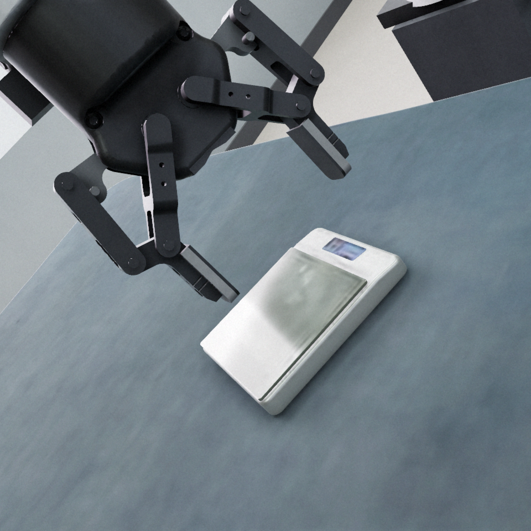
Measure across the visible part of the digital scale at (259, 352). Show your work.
Physical size: about 12.6 cm
Edges: (236, 382), (366, 244)
Size in pixels = sqrt((366 - 236)^2 + (382 - 244)^2) = 190 px
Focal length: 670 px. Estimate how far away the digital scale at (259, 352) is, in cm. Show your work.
Distance = focal length * physical size / size in pixels = 670 * 12.6 / 190 = 44.4 cm
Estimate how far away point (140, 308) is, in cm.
62.8
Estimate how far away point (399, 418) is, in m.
0.354
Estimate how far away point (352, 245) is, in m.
0.466
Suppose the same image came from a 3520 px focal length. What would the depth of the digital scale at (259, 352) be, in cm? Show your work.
Distance = focal length * physical size / size in pixels = 3520 * 12.6 / 190 = 233.4 cm
